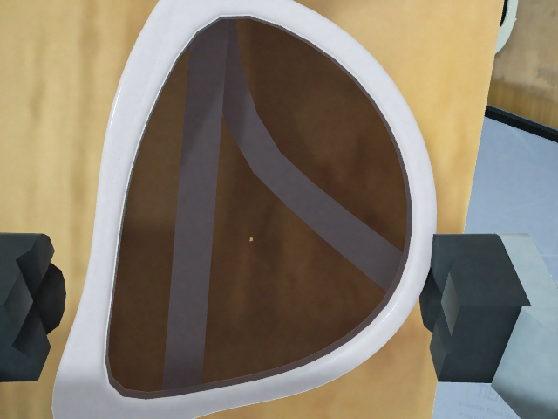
Along the camera's viewing axis, pixel (417, 175) is 0.089 meters out.
The pink cat eye sunglasses at (323, 250) appears at a camera distance of 0.091 meters.
The z-distance from the camera to pixel (520, 302) is 0.078 meters.
Pixel (438, 319) lies at roughly 0.089 meters from the camera.
Seen from the camera, pixel (100, 194) lies at a depth of 0.084 meters.
Measured from the camera, pixel (329, 41) is 0.083 meters away.
